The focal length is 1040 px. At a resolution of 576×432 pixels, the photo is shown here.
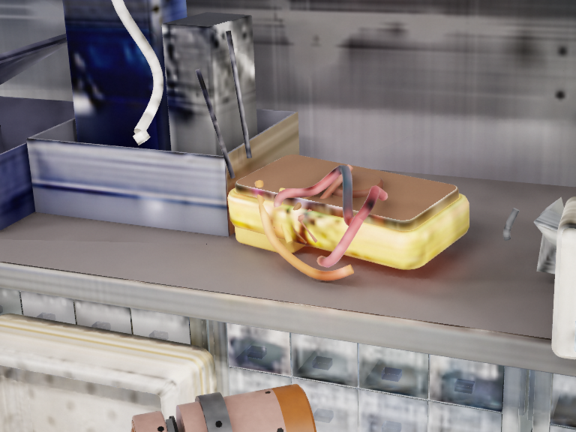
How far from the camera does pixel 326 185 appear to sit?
77.1 cm

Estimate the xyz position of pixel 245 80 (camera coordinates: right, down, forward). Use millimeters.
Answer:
(-37, -118, 907)

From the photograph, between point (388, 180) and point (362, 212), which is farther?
point (388, 180)

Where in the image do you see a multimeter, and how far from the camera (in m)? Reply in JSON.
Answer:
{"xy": [417, 233], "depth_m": 0.721}

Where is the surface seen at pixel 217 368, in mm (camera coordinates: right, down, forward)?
(-63, 137, 933)

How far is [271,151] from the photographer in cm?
90.5

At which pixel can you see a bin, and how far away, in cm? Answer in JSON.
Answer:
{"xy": [148, 196], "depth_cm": 86.5}

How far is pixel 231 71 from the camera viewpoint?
0.887 m

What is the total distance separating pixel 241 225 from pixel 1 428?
1.214 ft

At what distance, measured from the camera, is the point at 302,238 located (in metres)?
0.778

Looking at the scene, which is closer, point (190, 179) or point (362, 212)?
point (362, 212)

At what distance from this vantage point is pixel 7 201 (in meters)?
0.884

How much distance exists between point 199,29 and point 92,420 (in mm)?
389

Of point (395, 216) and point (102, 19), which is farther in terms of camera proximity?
point (102, 19)

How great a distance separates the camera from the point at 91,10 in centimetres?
89.7

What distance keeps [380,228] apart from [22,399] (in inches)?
18.35

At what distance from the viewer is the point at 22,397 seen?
1.018 m

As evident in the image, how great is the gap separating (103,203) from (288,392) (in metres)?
0.368

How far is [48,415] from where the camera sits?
1.012m
